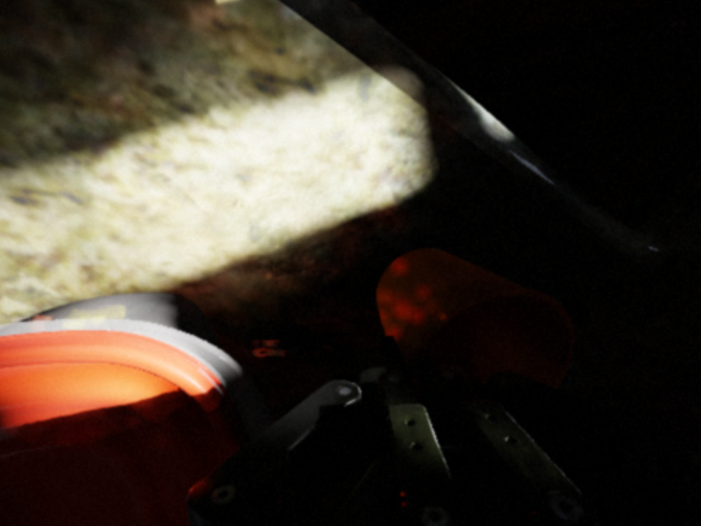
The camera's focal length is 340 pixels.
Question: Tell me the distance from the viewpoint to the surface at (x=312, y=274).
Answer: 22.1 cm

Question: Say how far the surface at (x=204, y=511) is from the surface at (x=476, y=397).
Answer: 7.9 cm

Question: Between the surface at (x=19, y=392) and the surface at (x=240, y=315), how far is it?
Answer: 11.0 cm

